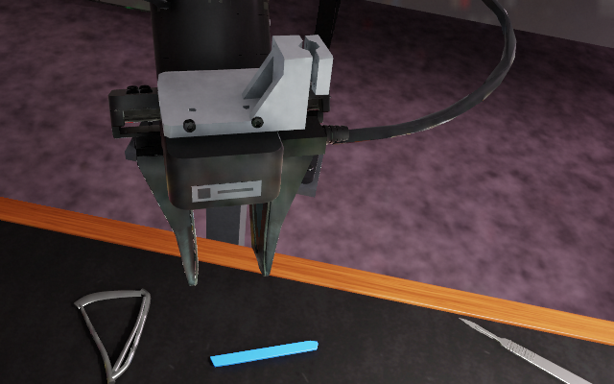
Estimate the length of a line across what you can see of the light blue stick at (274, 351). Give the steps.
Physical size ≈ 9.2 cm
Opposite edges: (212, 362), (317, 345)
Apparent size = √((317 - 212)² + (362 - 345)²) = 106 px
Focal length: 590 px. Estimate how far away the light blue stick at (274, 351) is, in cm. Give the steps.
Depth = focal length × physical size / apparent size = 590 × 9.2 / 106 = 51.2 cm
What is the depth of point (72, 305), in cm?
51.8
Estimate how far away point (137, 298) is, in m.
0.531
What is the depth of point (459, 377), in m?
0.515
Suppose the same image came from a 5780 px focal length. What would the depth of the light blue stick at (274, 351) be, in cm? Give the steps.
Depth = focal length × physical size / apparent size = 5780 × 9.2 / 106 = 501.7 cm
